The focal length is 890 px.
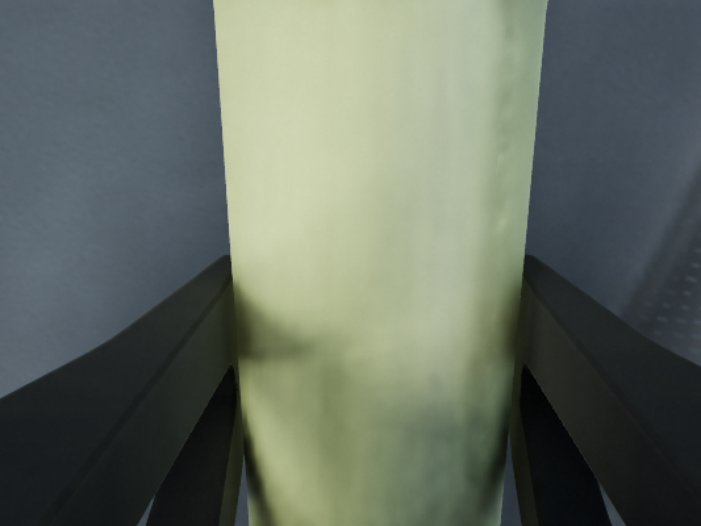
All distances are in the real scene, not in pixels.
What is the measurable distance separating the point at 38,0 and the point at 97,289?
2.09 inches

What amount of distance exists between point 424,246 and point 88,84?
96mm

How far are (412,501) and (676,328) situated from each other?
9.3 cm

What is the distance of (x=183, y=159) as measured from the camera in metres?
0.16

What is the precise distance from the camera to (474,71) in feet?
0.27

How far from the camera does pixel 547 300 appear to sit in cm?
9.1

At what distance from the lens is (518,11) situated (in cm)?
8.2

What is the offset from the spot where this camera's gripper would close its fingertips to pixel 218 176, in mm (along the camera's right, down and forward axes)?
(-28, -20, 48)

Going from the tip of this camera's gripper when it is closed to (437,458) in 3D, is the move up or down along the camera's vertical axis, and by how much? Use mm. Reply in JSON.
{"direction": "down", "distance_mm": 17}

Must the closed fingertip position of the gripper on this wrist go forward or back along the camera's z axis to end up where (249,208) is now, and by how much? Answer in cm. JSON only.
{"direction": "back", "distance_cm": 2.5}

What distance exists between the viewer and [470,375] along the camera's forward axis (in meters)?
0.09

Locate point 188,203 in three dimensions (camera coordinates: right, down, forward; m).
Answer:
(-0.030, -0.011, 0.165)

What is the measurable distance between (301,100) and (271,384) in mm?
32

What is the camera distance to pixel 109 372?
0.07 meters

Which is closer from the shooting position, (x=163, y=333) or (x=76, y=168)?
(x=163, y=333)

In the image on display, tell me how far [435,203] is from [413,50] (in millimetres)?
15

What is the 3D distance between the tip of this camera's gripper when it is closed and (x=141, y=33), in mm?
72

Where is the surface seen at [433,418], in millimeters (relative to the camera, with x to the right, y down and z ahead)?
(9, 16, 94)

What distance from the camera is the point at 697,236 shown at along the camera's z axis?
16.4 centimetres

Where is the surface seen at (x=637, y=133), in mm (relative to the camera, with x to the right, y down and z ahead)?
(52, -23, 159)

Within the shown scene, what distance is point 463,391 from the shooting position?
0.09 meters

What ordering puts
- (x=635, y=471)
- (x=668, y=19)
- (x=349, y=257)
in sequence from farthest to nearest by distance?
(x=668, y=19), (x=349, y=257), (x=635, y=471)

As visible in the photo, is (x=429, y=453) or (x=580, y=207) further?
(x=580, y=207)

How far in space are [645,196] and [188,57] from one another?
0.09m

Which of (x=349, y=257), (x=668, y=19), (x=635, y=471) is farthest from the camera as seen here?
(x=668, y=19)

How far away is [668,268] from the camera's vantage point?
0.545ft

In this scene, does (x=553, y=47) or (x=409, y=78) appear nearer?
(x=409, y=78)
